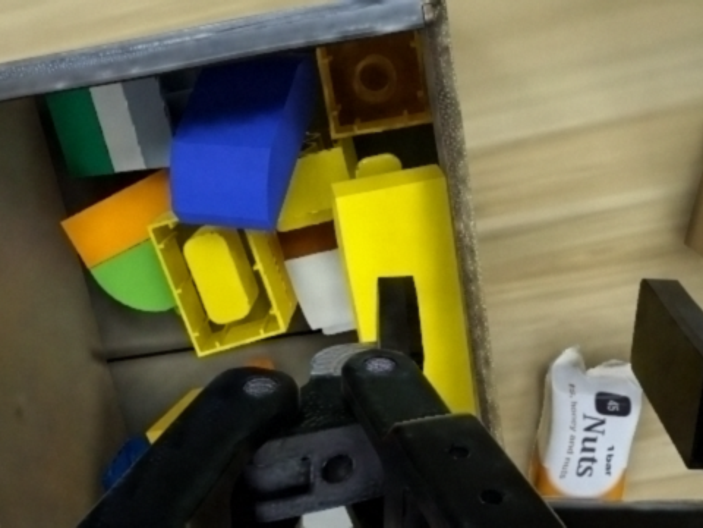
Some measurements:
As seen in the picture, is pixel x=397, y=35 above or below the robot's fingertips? Above.
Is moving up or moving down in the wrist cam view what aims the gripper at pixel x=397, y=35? Up.
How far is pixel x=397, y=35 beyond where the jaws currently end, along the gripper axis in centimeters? Approximately 11.0 cm.
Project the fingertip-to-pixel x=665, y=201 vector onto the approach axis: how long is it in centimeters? Approximately 14.1 cm.
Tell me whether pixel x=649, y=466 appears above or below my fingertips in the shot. Below.
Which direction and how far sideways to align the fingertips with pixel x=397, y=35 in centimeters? 2.4 cm left.
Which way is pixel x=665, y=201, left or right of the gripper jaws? Right.
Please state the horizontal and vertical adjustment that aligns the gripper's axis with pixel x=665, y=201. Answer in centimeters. 8.2 cm right / 1.9 cm down.
